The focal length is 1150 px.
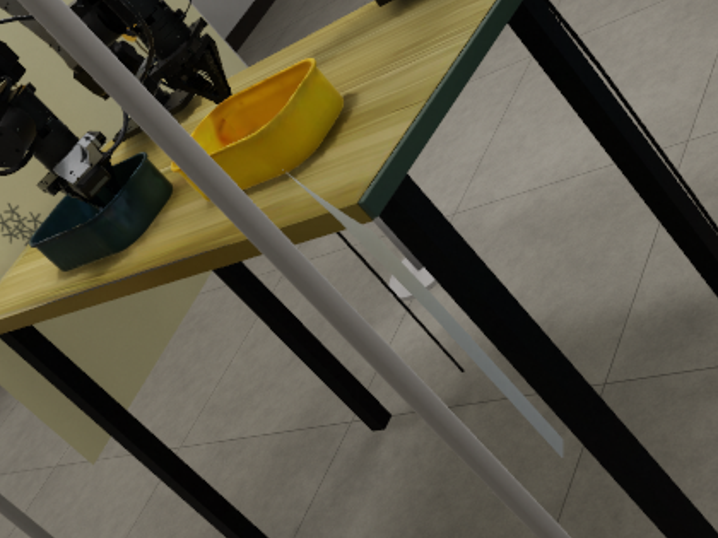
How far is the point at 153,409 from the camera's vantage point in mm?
2972

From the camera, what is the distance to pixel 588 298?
6.755 ft

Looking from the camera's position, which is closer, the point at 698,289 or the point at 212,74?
the point at 212,74

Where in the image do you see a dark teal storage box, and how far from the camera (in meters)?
(65, 245), 1.484 meters

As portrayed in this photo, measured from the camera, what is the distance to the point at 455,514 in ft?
6.15

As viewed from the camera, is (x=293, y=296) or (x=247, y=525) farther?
(x=293, y=296)

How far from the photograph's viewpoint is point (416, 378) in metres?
0.93

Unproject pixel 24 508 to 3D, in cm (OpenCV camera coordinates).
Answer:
(-89.9, 64.4, 306.5)

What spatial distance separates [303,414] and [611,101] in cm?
121.6

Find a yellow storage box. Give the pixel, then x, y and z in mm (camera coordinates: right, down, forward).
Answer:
(301, 96), at (-62, -186, 1226)

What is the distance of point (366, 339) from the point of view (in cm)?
89.7

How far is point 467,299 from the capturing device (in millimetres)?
1186

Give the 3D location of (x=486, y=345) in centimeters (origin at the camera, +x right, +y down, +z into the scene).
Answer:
(23.8, 14.4, 216.4)

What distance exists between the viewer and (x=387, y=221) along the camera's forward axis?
3.753 feet

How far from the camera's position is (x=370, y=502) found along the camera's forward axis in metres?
2.05

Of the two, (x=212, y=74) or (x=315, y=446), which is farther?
(x=315, y=446)

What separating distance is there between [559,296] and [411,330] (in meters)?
0.38

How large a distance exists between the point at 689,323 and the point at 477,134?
1.13 meters

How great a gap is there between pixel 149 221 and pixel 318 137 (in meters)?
0.31
